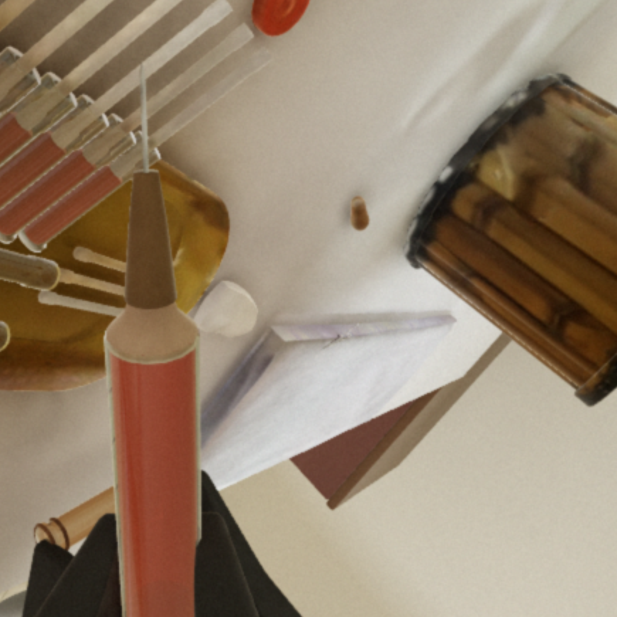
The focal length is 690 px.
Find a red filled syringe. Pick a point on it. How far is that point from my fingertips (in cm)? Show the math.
Where the fingertips would meet: pixel (163, 542), depth ≈ 9.7 cm
Red filled syringe: pixel (156, 331), depth ≈ 7.3 cm
Forward = object depth - fingertip depth = 7.3 - 9.7 = -2.4 cm
Right of the fingertips ≈ 0.1 cm
Down from the fingertips ≈ -3.3 cm
Straight-line distance = √(forward² + right² + down²) = √((-2.4)² + 0.1² + (-3.3)²) = 4.1 cm
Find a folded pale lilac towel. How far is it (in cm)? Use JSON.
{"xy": [301, 393], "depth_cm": 47.9}
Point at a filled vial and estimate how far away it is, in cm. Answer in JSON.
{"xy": [4, 75], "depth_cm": 13.3}
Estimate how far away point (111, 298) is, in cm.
24.9
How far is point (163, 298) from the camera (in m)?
0.072
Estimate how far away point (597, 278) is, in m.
0.364
